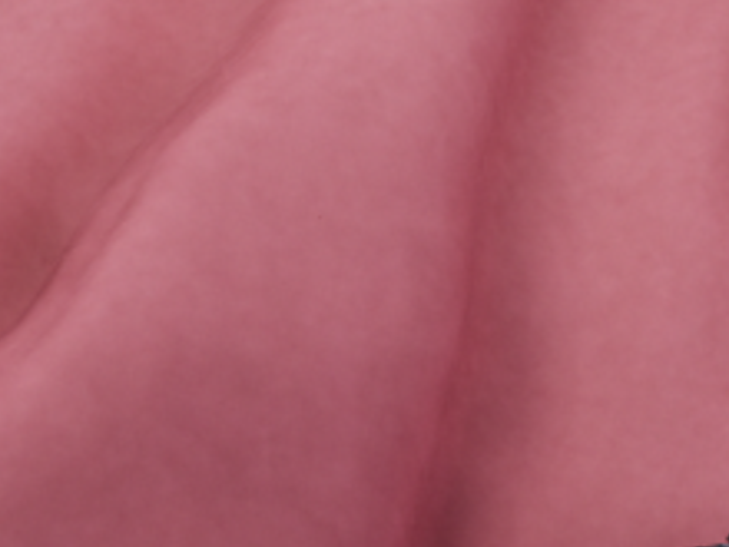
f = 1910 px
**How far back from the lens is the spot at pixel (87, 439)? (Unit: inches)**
4.9 inches or so.

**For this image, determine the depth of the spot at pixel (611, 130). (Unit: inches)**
Approximately 6.2 inches.

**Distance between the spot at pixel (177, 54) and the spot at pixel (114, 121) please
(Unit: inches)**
Roughly 0.3 inches.

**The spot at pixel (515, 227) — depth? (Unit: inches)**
Roughly 6.0 inches from the viewpoint.

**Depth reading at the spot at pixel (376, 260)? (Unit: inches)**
Estimated at 5.3 inches.

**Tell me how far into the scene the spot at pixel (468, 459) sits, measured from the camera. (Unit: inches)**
5.8 inches.

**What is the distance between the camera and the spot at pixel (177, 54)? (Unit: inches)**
Estimated at 5.9 inches.

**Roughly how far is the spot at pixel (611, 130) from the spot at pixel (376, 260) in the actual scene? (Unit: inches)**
Straight line: 1.2 inches.

